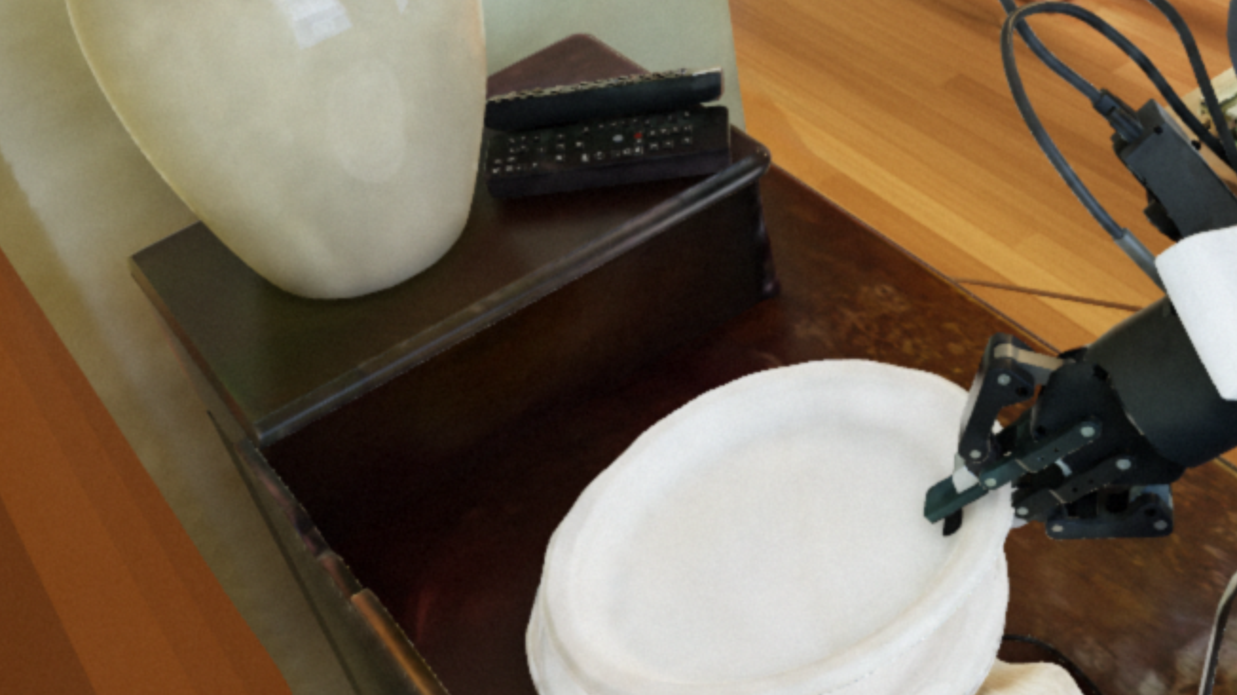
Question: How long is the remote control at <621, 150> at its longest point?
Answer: That's around 6.2 inches.

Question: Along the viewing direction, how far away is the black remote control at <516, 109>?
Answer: It's about 38.4 inches away.

